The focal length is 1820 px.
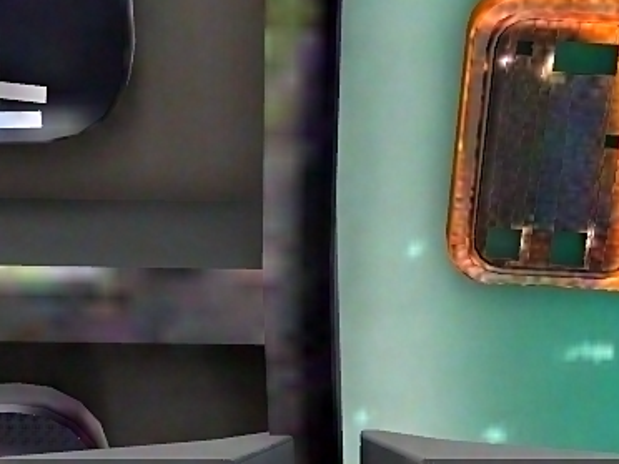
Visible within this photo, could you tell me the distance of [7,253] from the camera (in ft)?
0.589

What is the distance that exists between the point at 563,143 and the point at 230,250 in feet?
0.937

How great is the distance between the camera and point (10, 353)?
200 millimetres

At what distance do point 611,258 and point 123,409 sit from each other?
0.936 feet

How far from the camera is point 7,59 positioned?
176 millimetres

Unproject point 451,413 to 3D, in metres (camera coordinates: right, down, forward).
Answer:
(0.039, 0.050, 0.500)

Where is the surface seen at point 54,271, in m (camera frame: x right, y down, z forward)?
(-0.025, 0.004, 0.177)

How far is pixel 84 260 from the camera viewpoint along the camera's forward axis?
178 mm

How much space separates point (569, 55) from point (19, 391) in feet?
0.928

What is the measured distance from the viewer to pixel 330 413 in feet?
0.603

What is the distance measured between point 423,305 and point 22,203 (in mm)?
302

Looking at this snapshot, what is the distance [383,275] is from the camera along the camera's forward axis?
0.481m

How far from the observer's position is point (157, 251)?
18.0 centimetres

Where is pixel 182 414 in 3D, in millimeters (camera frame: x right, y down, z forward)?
(-14, 20, 203)

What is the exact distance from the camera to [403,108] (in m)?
0.461

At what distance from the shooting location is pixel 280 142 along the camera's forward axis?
17.1cm
